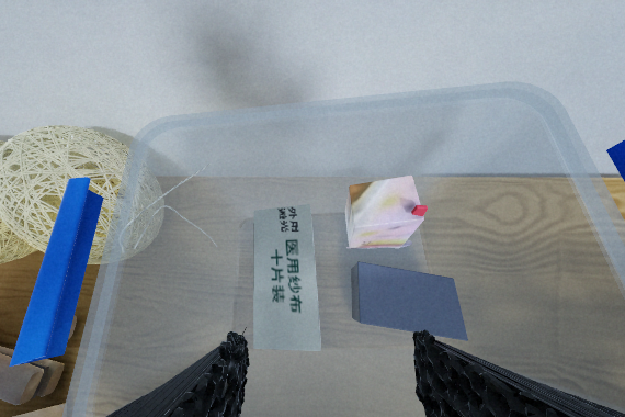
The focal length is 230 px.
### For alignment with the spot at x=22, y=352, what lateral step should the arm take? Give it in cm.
Close to 12 centimetres left.

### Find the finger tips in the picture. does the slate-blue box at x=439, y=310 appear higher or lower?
The slate-blue box at x=439, y=310 is higher in the picture.

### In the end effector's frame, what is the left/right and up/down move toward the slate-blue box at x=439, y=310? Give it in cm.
Move the gripper 10 centimetres right and 4 centimetres down.

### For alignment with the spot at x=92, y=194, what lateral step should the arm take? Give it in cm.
Close to 12 centimetres left.

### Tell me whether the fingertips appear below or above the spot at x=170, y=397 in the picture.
In the picture, the fingertips are above the spot at x=170, y=397.

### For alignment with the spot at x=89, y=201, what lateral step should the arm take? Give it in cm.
Close to 12 centimetres left.

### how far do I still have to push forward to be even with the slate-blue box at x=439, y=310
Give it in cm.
It's 9 centimetres.

